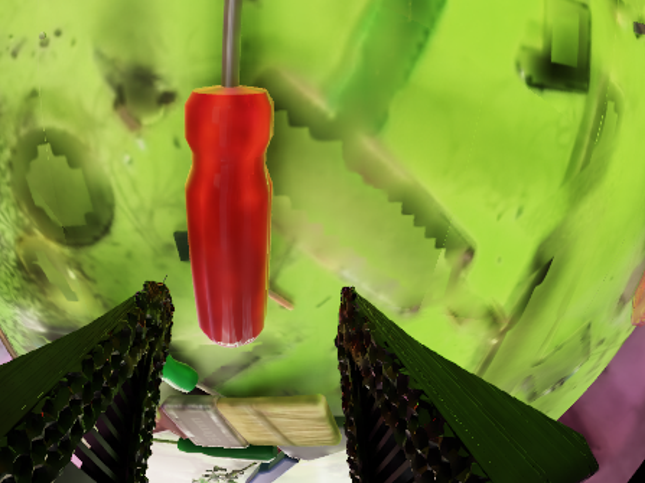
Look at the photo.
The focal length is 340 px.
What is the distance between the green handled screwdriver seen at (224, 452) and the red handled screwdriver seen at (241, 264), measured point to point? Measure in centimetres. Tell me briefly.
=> Somewhere around 17.9 centimeters.
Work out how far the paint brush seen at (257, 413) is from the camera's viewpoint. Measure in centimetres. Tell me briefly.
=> Looks like 18.4 centimeters.
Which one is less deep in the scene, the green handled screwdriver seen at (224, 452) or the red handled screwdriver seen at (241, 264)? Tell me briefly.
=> The red handled screwdriver, it seems.
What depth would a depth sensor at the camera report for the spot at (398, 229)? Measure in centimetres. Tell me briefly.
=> Around 15.5 centimeters.
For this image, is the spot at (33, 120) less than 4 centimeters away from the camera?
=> No.
